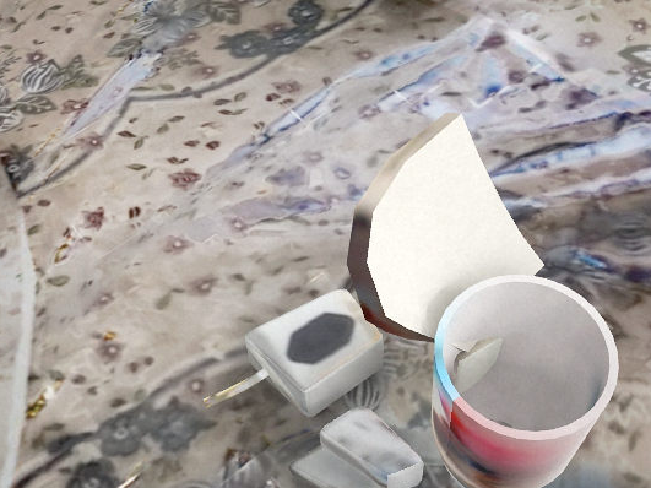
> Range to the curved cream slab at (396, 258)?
about 286 millimeters
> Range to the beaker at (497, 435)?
about 270 millimeters
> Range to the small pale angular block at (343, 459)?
about 351 millimeters
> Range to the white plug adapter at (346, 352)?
about 361 millimeters
